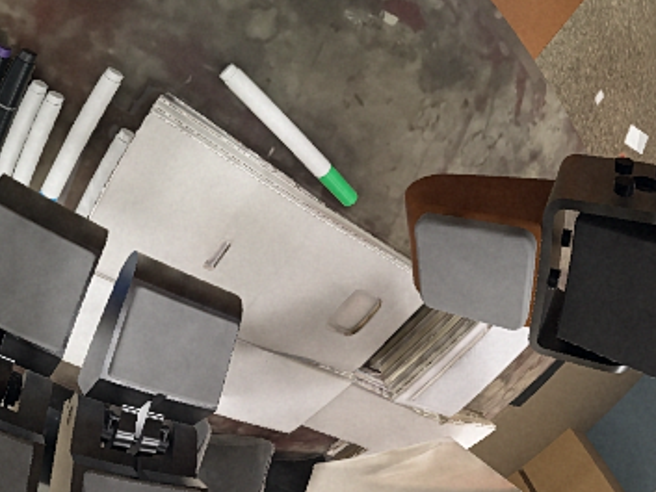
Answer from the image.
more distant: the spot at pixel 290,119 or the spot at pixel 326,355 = the spot at pixel 326,355
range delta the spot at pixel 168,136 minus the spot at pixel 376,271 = -10.7 cm
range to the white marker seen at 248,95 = 22.6 cm
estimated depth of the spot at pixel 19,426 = 6.2 cm
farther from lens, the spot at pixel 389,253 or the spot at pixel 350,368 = the spot at pixel 350,368
